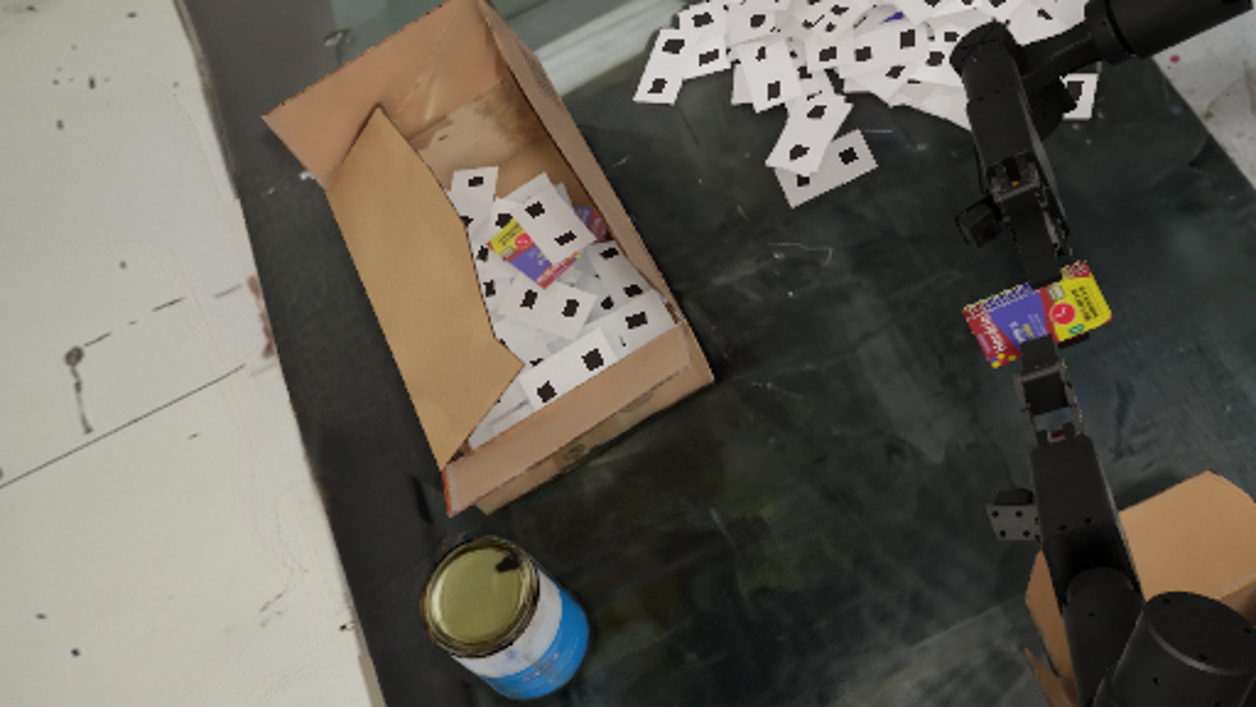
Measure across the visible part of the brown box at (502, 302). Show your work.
Physical size: about 43.8 cm
Edges: (363, 52), (588, 455)
Size in pixels = sqrt((588 - 363)^2 + (455 - 52)^2) = 462 px
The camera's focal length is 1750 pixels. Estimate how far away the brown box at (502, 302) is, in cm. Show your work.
Distance from the camera = focal length * physical size / size in pixels = 1750 * 43.8 / 462 = 165.9 cm
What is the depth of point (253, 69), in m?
2.04
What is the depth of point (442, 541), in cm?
165.1
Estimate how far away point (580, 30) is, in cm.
189.1
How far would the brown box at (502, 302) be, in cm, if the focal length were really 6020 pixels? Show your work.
Distance from the camera = focal length * physical size / size in pixels = 6020 * 43.8 / 462 = 570.7 cm
